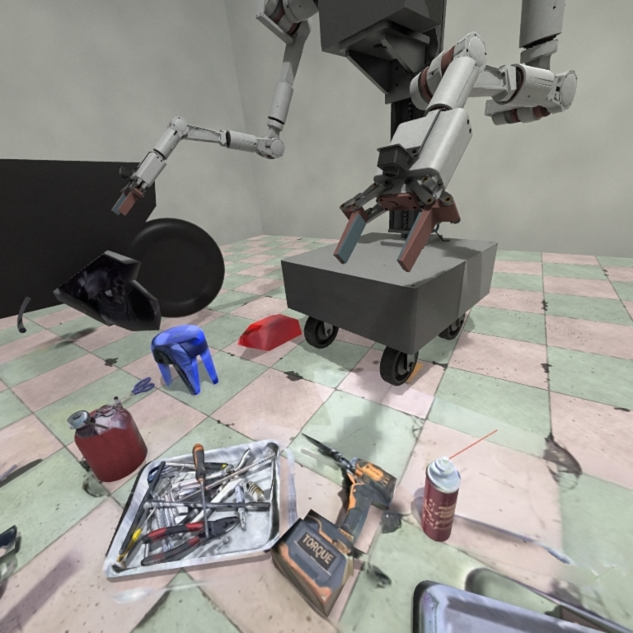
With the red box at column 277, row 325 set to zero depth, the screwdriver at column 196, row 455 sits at -49.4 cm.
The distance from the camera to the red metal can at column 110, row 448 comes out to 71.1 cm.
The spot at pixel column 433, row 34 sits 81.2 cm from the camera.
